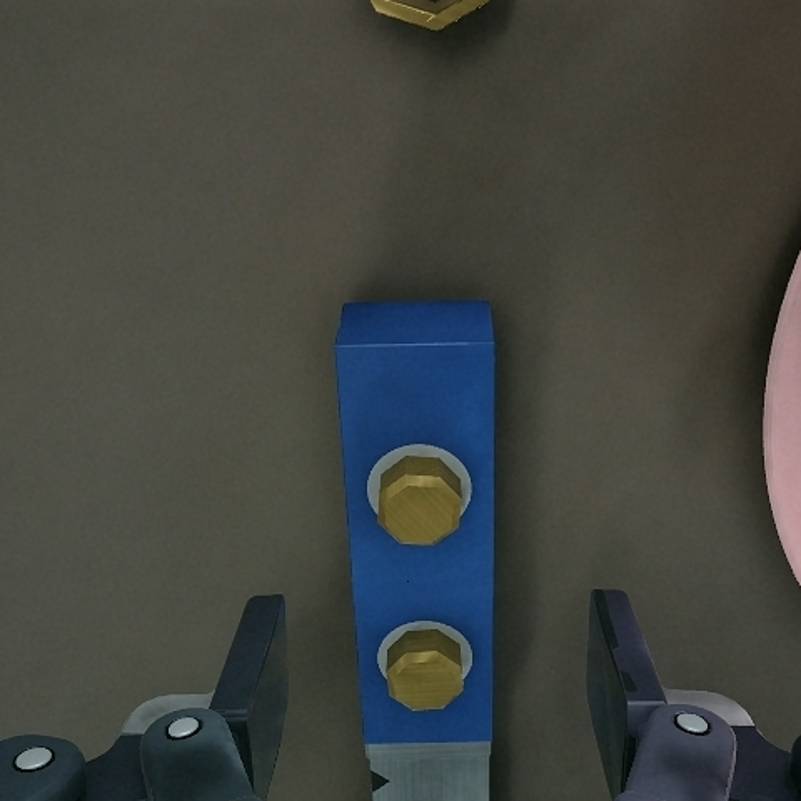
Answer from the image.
Query: Would a 4 centimeters slot accommodate the brass fastener @ <406, 508> widthwise?
Result: yes
